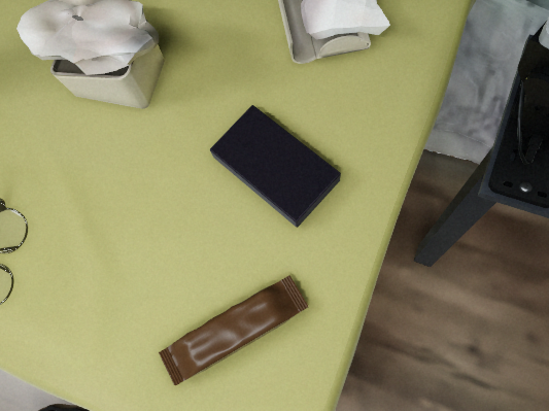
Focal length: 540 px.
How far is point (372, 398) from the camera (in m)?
1.258
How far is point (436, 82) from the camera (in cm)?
65.9
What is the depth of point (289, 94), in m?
0.684
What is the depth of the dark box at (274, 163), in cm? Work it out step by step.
Actual span ≈ 14.2 cm
Edge pixels: (231, 126), (320, 201)
Span in pixels = √((320 − 231)² + (201 − 126)²) = 116 px
Distance = focal length × actual span ÷ span in pixels = 540 × 14.2 ÷ 116 = 66.1 cm
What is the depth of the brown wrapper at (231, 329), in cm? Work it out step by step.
Actual span ≈ 17.1 cm
Edge pixels: (165, 369), (299, 290)
Span in pixels = √((299 − 165)² + (369 − 290)²) = 156 px
Distance = focal length × actual span ÷ span in pixels = 540 × 17.1 ÷ 156 = 59.2 cm
